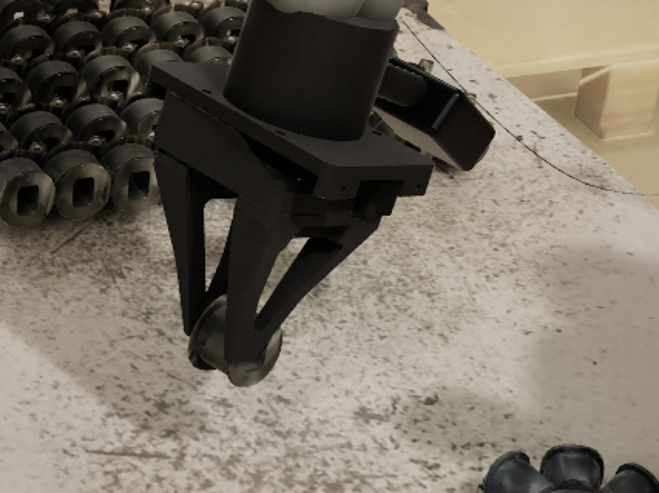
<question>I want to know how far the spot at (108, 173) is from the camera. Tell me briefly.</question>
<answer>Estimated at 105.2 cm.</answer>
<question>How distant is the spot at (67, 201) from the spot at (11, 199)? Tell me briefly.</question>
<answer>Roughly 2.9 cm in a straight line.</answer>
<question>Of the spot at (252, 213) and the spot at (11, 199), which lies nearer to the camera? Tell me briefly.</question>
<answer>Closer: the spot at (252, 213)</answer>
